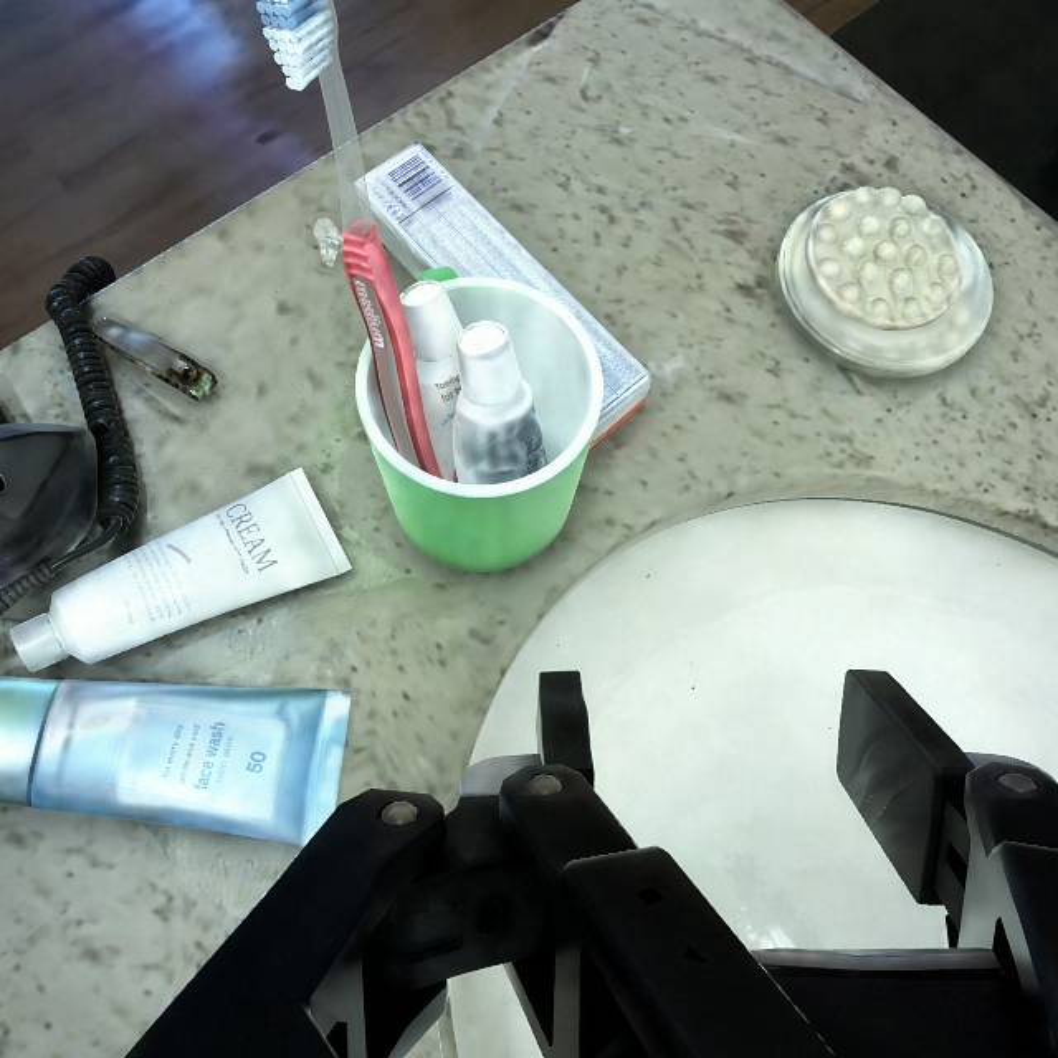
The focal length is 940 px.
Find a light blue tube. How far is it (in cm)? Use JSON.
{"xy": [275, 791], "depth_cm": 31.9}
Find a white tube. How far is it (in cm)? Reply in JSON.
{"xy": [210, 572], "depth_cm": 33.1}
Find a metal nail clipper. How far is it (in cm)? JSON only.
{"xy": [151, 349], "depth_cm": 37.2}
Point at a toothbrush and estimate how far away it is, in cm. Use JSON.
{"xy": [301, 53], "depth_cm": 21.1}
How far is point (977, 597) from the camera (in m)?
0.43
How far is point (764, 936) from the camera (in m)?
0.44
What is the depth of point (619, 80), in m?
0.45
